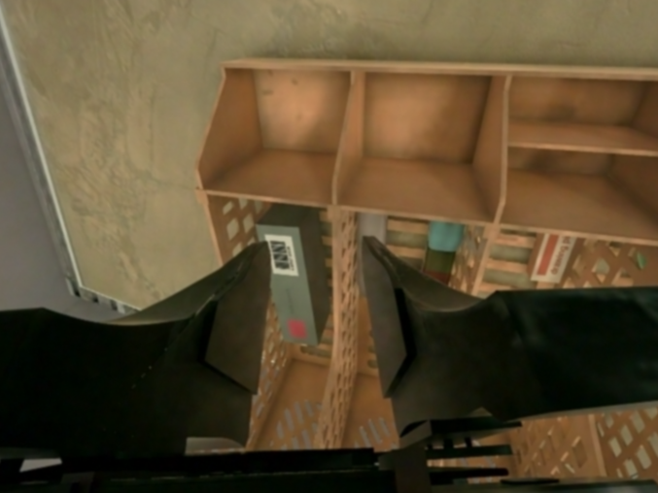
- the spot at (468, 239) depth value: 0.214 m.
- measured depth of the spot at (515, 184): 0.200 m.
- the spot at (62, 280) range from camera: 0.476 m.
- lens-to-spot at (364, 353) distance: 0.374 m.
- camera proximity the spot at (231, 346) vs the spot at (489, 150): The spot at (231, 346).
